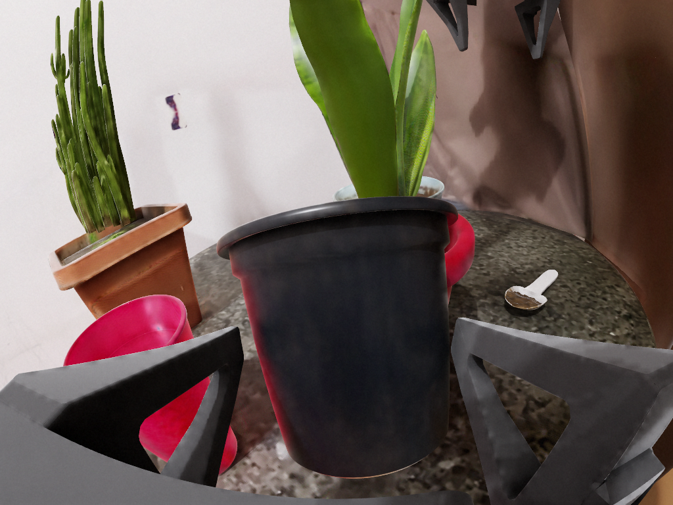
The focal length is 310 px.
1. Looking at this frame, should the TCP go left to align with the white scoop? Write 1 for yes and 0 for no.
0
2. how far ahead along the gripper direction is the green snake plant at <347, 85>
Give it in mm.
about 72 mm
3. Forward gap along the tool axis between gripper tips and the white scoop in mm?
about 177 mm
4. How far is the square terracotta pot at <135, 247> beyond where the jaws currently end, along the gripper axis in mm?
about 164 mm
5. What direction, left or right, puts the gripper in line with the square terracotta pot at <135, 247>?
left
